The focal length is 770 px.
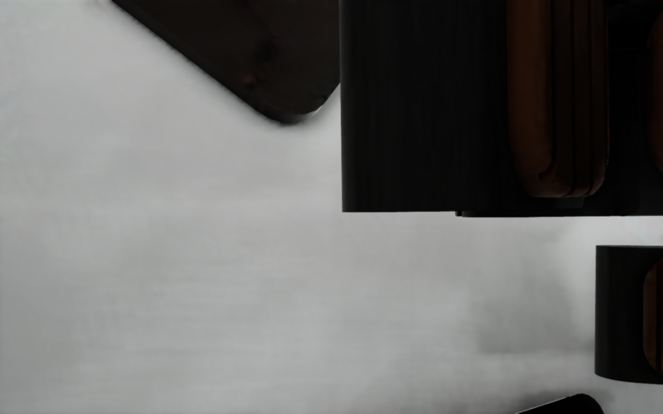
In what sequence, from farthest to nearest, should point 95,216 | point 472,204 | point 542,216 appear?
point 95,216, point 542,216, point 472,204

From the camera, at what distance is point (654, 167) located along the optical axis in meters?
0.066

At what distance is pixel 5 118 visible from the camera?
0.355 ft

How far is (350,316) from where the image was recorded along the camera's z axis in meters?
0.119

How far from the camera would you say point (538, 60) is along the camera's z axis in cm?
4.8

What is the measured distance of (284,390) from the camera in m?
0.109

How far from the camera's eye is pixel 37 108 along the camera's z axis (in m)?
0.111

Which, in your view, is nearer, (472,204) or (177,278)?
(472,204)

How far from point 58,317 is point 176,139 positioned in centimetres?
3.3

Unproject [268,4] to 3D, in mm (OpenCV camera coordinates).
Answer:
(-11, -35, 133)

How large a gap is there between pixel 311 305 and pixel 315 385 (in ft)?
0.039

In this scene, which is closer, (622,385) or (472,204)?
(472,204)

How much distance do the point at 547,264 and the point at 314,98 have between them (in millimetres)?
53

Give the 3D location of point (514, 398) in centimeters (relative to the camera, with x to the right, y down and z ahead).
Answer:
(3.0, 3.1, 12.6)

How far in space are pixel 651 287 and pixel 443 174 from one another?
0.240ft

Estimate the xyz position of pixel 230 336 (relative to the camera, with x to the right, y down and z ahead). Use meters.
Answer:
(-0.014, 0.018, 0.109)

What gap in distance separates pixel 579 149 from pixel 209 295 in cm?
6.8

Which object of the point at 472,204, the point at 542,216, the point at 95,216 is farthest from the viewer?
the point at 95,216

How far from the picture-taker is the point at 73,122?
112 millimetres

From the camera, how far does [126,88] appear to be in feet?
0.388

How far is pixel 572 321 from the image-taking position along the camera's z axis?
138 millimetres

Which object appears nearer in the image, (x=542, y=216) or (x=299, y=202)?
(x=542, y=216)

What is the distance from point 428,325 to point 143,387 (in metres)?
0.047
